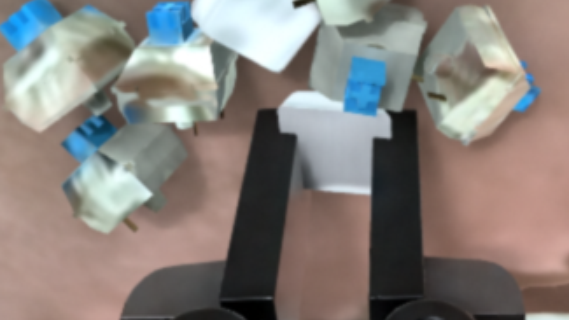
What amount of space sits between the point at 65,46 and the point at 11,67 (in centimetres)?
1.1

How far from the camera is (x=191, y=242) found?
16.1cm

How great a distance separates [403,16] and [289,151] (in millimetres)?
25

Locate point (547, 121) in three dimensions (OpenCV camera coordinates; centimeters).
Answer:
(4.3, -0.6, 13.3)

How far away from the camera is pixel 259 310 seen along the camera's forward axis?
10.4 cm

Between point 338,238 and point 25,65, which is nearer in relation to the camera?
point 25,65

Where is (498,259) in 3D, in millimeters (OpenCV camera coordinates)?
(41, 19, 157)

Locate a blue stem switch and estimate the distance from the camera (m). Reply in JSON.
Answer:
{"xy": [470, 44], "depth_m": 0.112}

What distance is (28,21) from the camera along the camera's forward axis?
4.76 inches

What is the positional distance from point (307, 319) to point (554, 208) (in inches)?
2.23

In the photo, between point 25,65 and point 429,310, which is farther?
point 25,65

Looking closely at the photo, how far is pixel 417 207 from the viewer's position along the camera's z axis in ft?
0.36

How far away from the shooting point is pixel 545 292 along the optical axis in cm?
16.7

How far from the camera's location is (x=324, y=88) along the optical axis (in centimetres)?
12.0

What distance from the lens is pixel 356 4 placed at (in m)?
0.10

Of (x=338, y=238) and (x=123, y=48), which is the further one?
(x=338, y=238)

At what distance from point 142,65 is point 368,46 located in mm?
31

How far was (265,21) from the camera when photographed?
0.12 metres
